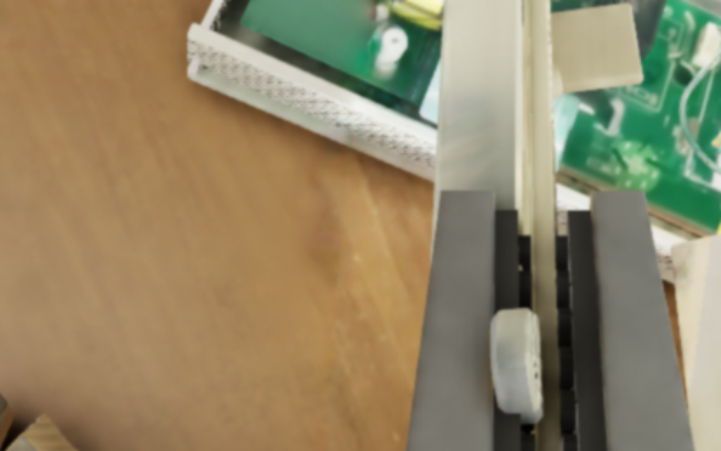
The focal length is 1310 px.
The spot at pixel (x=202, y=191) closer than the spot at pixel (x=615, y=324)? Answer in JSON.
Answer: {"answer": false}
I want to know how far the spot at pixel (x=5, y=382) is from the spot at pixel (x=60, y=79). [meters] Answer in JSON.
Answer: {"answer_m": 0.084}
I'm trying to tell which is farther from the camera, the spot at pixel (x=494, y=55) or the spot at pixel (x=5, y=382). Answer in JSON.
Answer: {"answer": "spot at pixel (x=5, y=382)"}
